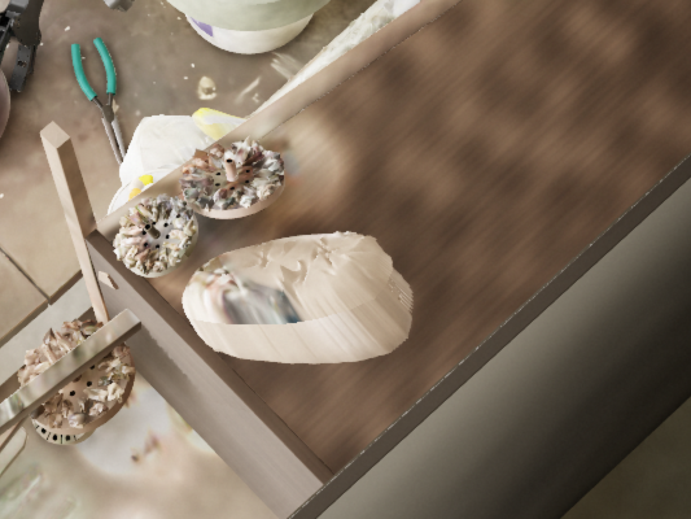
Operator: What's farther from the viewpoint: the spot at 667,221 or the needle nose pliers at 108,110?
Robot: Of the spot at 667,221 and the needle nose pliers at 108,110, the camera is farther from the needle nose pliers at 108,110.
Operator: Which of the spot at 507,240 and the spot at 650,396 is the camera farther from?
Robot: Comparing the spot at 507,240 with the spot at 650,396, the object at greater depth is the spot at 650,396.
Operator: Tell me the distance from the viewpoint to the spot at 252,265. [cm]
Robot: The camera sees the spot at 252,265 at a depth of 376 cm.
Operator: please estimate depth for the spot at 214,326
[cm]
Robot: From the lens, the spot at 214,326 is about 373 cm away.
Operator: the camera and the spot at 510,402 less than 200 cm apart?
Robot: no
